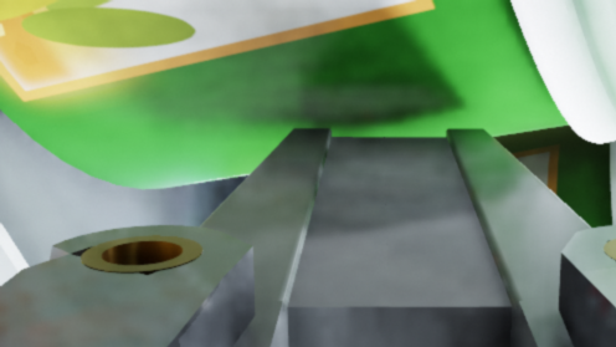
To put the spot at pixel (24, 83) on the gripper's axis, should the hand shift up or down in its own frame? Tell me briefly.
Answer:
It's up in the gripper's frame.
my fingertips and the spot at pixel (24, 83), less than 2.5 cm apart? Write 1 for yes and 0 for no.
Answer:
0
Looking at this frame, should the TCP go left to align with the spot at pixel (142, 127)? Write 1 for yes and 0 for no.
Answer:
1
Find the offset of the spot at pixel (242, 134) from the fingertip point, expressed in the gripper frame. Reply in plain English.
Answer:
1.9 cm left, 0.9 cm up and 1.3 cm forward in the hand's frame.
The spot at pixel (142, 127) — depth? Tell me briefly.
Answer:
Its depth is about 11.9 cm.
